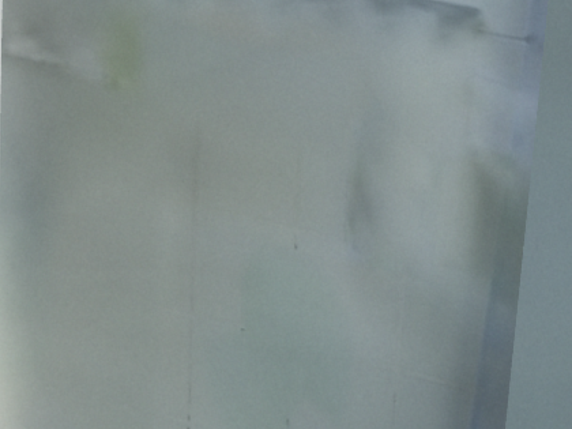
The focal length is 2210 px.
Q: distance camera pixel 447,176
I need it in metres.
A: approximately 1.73 metres
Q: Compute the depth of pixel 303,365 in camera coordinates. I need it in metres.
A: approximately 1.85 metres
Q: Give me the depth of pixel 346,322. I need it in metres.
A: approximately 1.82 metres
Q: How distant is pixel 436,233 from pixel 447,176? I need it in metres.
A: approximately 0.05 metres
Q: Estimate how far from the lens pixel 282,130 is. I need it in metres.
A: approximately 1.80 metres
